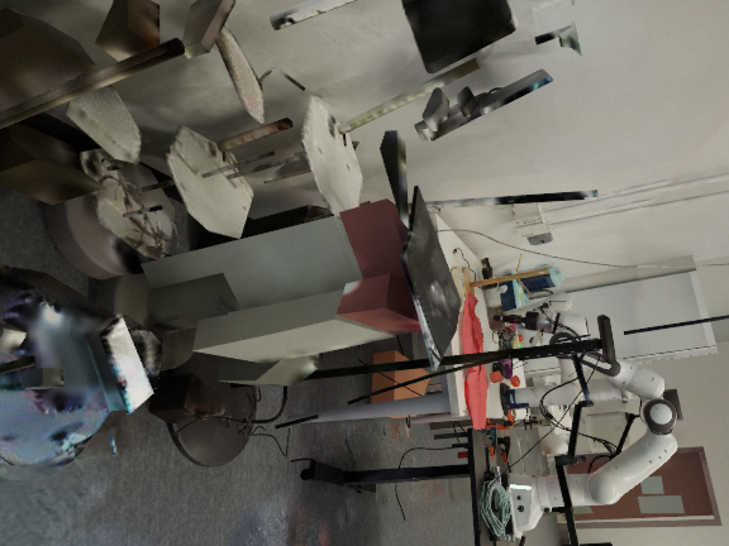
[request] distance point x=93, y=463 and the red cloth at x=477, y=376
[reply] My estimate is 137 centimetres.
[request] What's the as-the-crow-flies distance from the wooden mug tree at x=467, y=286 to point x=663, y=317?
[reply] Close to 151 centimetres.
[request] Measure point x=84, y=515 to point x=543, y=224, straight line.
[reply] About 178 centimetres.
[request] How far does the camera sit from the wooden mug tree at x=467, y=286?
[reply] Its depth is about 235 centimetres.
[request] Distance of the red cloth at x=477, y=376 from the lens?
[reply] Close to 220 centimetres.
[request] farther from camera: point x=429, y=531 or point x=123, y=469?
[reply] Point x=429, y=531 is the farther one.
